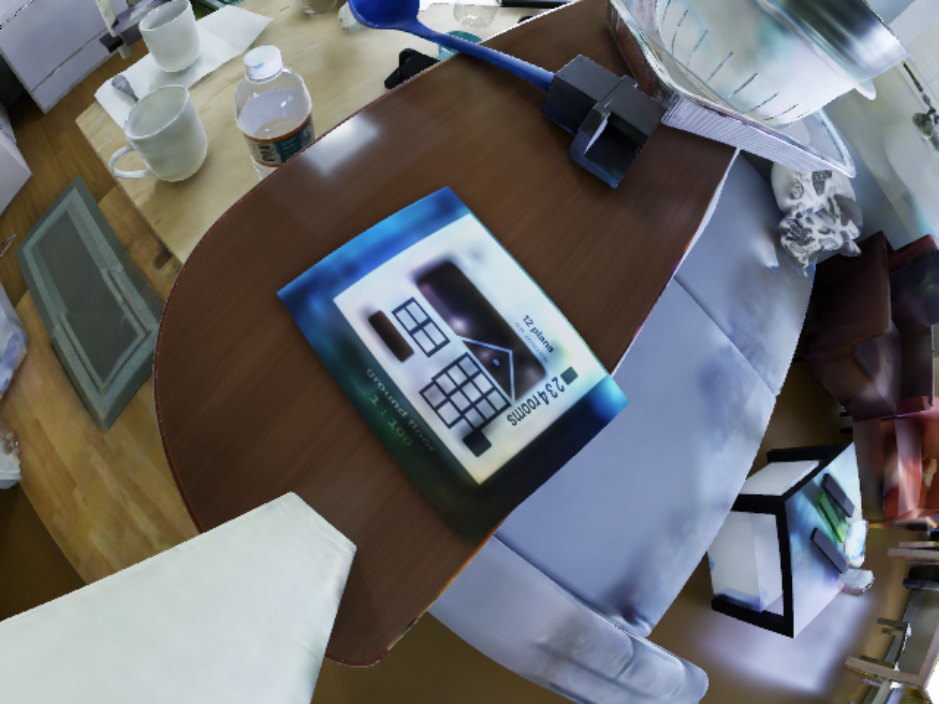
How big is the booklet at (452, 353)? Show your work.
True size ≈ 18.3 cm
Opposite edges: (358, 235), (551, 477)
Size in pixels = √((551 − 358)² + (477 − 235)²) = 310 px
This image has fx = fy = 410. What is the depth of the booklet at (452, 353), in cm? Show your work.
Depth = focal length × true size / size in pixels = 410 × 18.3 / 310 = 24.2 cm
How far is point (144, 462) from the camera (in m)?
1.063
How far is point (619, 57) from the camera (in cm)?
34.2
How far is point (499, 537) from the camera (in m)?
0.820
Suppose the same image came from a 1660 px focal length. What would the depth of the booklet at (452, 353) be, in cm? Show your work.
Depth = focal length × true size / size in pixels = 1660 × 18.3 / 310 = 98.0 cm
